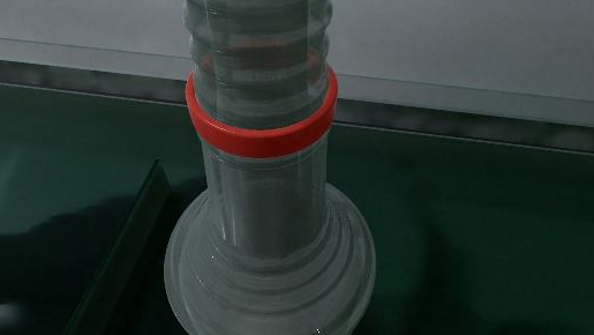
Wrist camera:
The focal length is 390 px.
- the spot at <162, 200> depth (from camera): 11.1 inches
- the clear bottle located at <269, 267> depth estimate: 3.8 inches
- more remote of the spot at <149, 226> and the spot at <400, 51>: the spot at <400, 51>
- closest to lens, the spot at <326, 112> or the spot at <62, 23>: the spot at <326, 112>
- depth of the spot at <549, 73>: 15.3 inches
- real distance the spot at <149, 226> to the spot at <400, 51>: 12.0 inches
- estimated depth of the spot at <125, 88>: 14.5 inches
